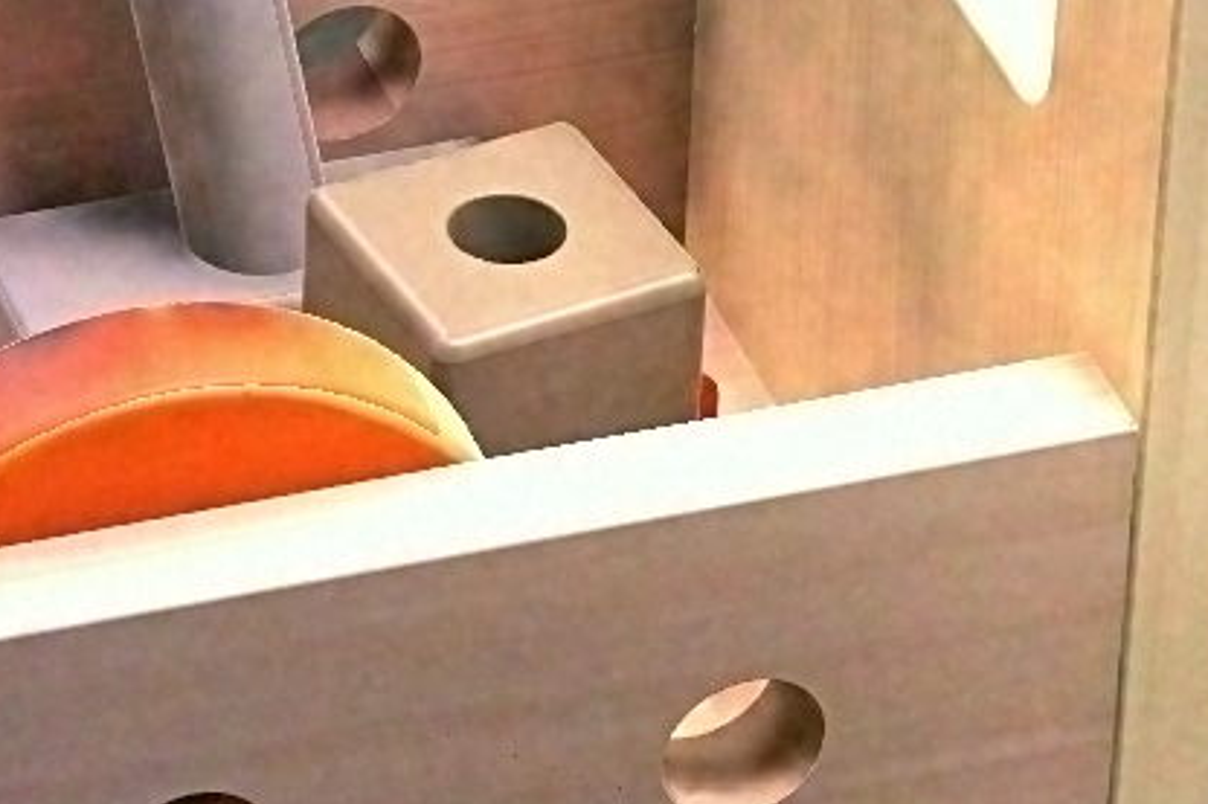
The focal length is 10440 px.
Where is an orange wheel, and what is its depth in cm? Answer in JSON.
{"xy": [45, 471], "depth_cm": 91.5}
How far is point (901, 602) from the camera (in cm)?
94.7
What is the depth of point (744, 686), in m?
1.01
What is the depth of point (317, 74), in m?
1.04
